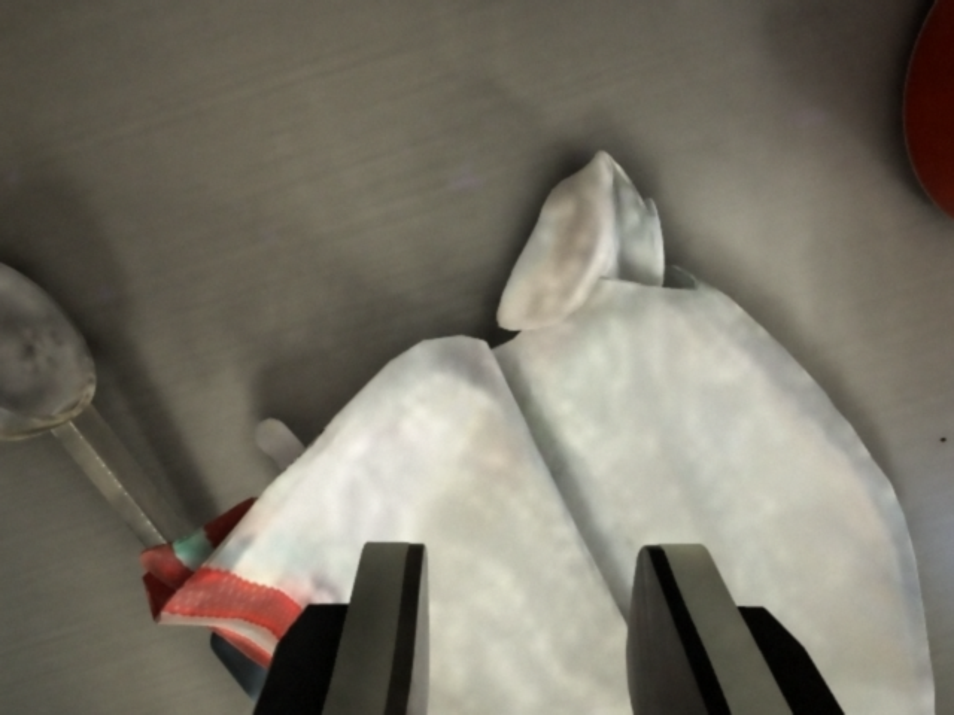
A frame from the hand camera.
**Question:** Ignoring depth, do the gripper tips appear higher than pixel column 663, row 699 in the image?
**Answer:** Yes

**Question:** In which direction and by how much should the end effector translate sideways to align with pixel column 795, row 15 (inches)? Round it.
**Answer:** 3 in to the right

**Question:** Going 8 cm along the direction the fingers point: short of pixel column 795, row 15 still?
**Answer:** Yes

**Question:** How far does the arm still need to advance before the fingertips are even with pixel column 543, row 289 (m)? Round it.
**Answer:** About 0.09 m

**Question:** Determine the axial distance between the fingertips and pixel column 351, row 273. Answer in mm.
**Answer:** About 106 mm

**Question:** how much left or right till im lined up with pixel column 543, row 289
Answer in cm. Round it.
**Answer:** 1 cm to the right

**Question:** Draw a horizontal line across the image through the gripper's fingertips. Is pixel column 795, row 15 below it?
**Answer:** No

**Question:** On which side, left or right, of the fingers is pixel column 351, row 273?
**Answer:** Left

